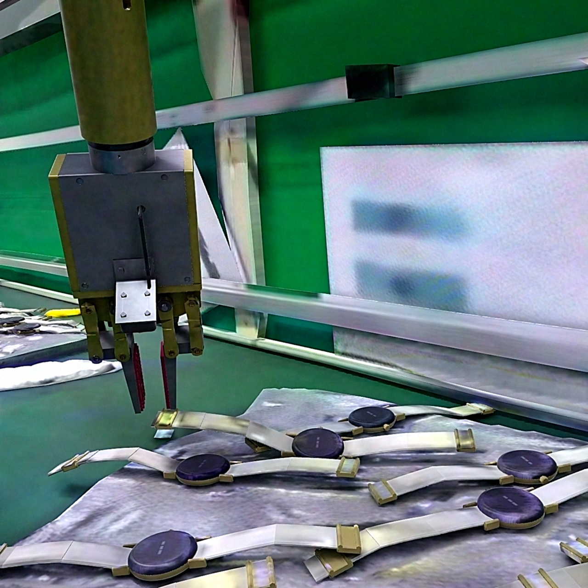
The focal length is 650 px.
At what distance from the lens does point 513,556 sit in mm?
328

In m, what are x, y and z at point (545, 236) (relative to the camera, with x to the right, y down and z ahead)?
(0.192, -0.044, 0.497)

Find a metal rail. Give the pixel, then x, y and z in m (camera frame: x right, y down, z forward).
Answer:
(410, 323), at (0.108, 0.027, 0.598)

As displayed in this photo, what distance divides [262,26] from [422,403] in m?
0.432

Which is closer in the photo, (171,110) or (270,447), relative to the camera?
(270,447)

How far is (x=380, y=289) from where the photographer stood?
628mm

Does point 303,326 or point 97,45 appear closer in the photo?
point 97,45

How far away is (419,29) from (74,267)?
0.357 meters

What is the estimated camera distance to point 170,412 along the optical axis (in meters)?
0.456

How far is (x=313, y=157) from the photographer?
68.4cm

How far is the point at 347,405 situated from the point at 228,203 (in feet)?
1.088

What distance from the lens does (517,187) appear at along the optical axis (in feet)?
1.651

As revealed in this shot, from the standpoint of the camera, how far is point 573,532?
34.5 centimetres

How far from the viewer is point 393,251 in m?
0.605

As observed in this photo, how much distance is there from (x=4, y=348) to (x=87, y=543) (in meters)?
0.517

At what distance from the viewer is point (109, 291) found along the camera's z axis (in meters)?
0.462

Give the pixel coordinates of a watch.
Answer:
[27, 329]

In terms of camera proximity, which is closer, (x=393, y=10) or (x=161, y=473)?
(x=161, y=473)

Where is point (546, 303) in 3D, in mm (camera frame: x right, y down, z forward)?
(198, 7, 508)
